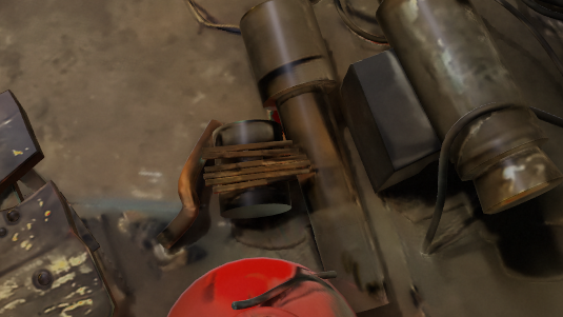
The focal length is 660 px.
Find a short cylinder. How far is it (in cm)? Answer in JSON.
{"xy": [244, 199], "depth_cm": 117.0}
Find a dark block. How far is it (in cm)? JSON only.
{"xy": [388, 129], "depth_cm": 117.6}
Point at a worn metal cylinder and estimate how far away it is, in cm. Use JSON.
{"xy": [444, 81], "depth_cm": 112.2}
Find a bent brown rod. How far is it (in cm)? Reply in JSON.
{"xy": [186, 196], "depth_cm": 122.4}
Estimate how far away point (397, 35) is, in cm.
118.8
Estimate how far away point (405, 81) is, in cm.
119.2
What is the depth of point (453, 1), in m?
1.146
